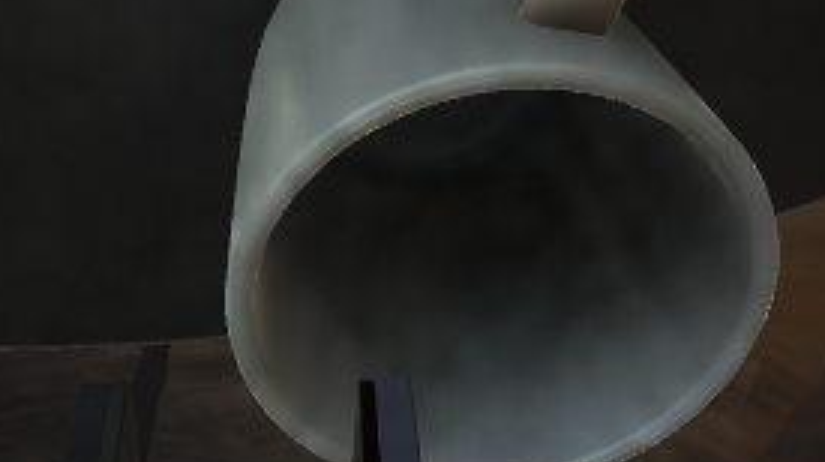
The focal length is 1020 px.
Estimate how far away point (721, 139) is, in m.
0.151
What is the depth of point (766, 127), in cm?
27.2
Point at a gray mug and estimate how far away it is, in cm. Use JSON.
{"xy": [604, 241], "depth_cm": 21.8}
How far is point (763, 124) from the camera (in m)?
0.271
